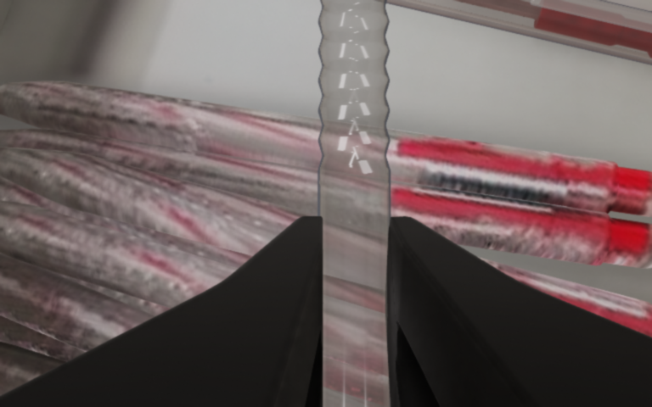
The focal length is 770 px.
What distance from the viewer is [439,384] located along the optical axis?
0.060m

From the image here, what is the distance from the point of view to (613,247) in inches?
5.37

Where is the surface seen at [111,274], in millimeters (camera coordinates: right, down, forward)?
(-36, 12, 128)

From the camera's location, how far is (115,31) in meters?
0.153

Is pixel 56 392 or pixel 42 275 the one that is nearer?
pixel 56 392

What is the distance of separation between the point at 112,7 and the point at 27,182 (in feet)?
0.140

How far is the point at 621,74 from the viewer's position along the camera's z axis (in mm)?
150

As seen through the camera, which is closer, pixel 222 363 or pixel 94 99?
pixel 222 363

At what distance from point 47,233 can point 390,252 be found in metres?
0.066

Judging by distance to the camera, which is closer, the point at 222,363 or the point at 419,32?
the point at 222,363

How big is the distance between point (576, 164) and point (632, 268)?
0.94 inches

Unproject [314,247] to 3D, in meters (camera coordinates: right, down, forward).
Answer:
(-0.001, 0.004, 0.074)

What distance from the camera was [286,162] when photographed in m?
0.141

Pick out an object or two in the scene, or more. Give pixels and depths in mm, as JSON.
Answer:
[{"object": "pen", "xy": [90, 180], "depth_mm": 130}]

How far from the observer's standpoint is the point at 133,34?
0.153 m

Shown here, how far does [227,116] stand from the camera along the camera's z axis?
5.51 inches

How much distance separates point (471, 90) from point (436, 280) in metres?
0.095

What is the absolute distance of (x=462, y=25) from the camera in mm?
152
